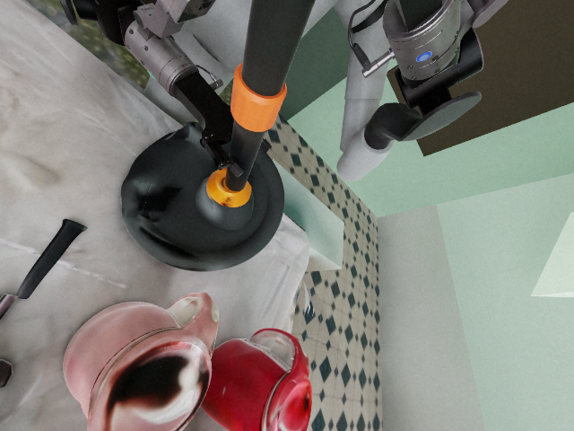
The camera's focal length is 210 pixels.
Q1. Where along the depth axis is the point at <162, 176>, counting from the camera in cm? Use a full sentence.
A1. Along the camera's viewing axis, the point at <162, 176> is 49.0 centimetres out.

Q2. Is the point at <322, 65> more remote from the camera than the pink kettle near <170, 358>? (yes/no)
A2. yes

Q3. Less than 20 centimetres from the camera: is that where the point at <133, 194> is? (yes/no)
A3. no

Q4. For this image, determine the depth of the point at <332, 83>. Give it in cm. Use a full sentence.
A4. The depth of the point at <332, 83> is 166.8 centimetres.

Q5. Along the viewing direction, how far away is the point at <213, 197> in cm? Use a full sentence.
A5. The point at <213, 197> appears at a camera distance of 47.0 centimetres.

